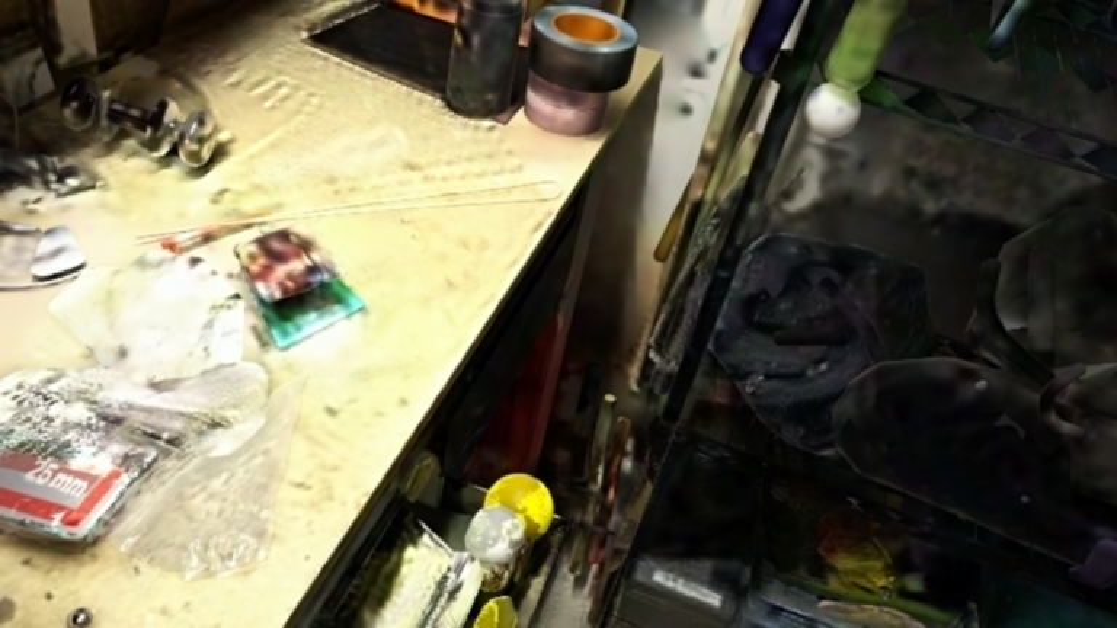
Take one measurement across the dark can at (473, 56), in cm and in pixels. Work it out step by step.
Physical size ≈ 8.3 cm
Edges: (451, 54), (516, 62)
Apparent size = √((516 − 451)² + (62 − 54)²) = 65 px
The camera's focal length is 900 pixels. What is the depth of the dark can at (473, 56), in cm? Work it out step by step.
Distance = focal length × physical size / apparent size = 900 × 8.3 / 65 = 114.9 cm
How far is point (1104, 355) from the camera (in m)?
1.105
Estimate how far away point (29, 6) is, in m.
0.990
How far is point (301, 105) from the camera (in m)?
1.136
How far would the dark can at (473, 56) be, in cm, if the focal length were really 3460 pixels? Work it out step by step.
Distance = focal length × physical size / apparent size = 3460 × 8.3 / 65 = 441.8 cm
